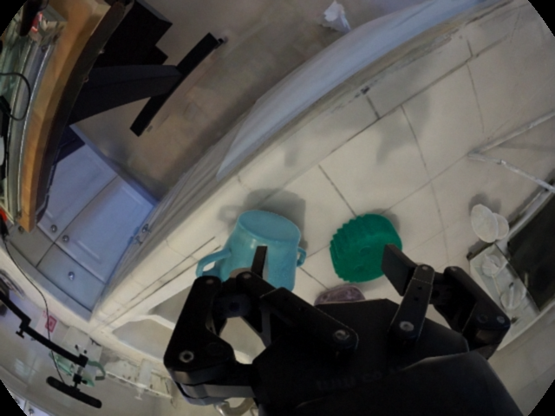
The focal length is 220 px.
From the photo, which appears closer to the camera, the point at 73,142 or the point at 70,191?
the point at 70,191

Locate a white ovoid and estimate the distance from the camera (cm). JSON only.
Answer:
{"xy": [485, 225], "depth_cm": 21.8}

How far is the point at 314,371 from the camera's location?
5.6 cm

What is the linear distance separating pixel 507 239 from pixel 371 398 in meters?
0.476

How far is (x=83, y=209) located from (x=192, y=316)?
3.849ft

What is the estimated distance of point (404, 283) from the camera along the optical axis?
115 millimetres

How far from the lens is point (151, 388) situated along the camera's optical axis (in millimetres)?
801

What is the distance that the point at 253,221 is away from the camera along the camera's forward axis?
22.8 centimetres

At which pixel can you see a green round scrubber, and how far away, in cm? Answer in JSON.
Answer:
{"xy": [357, 241], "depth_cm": 24.4}

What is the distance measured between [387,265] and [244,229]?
0.130 metres

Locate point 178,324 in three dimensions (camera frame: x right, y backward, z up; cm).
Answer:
(-3.8, -7.2, -4.4)

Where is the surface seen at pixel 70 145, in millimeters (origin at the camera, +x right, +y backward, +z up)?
(-1170, -852, 356)

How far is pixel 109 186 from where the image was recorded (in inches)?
39.73

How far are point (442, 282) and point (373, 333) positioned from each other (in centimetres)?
6.3

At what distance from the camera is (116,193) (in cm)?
103.7

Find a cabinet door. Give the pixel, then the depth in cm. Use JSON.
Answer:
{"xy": [105, 252], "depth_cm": 82.0}

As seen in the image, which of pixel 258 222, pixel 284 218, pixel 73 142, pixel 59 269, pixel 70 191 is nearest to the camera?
pixel 258 222

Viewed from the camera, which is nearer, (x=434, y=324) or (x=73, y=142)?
(x=434, y=324)

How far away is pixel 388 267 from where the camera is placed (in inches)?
5.48

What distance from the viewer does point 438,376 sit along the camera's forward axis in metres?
0.026
